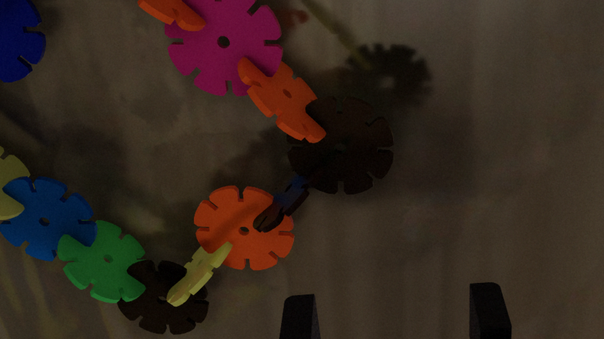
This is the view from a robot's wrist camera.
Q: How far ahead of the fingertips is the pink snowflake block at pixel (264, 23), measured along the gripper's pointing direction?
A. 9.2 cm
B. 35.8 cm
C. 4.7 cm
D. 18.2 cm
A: C. 4.7 cm
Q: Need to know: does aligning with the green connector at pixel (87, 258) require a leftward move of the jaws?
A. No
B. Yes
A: B. Yes
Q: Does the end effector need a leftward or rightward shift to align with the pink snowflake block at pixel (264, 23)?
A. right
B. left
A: B. left
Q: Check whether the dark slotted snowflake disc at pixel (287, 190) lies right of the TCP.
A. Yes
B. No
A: B. No
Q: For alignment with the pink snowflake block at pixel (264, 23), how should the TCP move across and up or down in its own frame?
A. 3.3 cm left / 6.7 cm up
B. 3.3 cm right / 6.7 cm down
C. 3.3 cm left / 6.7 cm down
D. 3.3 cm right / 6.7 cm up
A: A. 3.3 cm left / 6.7 cm up
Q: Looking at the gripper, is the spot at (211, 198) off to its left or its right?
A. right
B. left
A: B. left
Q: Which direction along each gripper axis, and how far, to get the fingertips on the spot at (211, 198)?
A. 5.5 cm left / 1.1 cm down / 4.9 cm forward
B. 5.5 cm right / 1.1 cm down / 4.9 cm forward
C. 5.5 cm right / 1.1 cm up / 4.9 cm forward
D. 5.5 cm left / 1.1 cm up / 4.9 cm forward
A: D. 5.5 cm left / 1.1 cm up / 4.9 cm forward
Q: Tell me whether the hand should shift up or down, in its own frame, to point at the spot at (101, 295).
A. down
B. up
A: A. down
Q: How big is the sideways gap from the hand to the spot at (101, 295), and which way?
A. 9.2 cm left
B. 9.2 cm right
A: A. 9.2 cm left
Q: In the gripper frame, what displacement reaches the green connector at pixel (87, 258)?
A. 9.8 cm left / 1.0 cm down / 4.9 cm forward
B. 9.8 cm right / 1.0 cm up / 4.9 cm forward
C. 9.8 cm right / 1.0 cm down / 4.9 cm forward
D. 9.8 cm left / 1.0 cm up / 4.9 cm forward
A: A. 9.8 cm left / 1.0 cm down / 4.9 cm forward
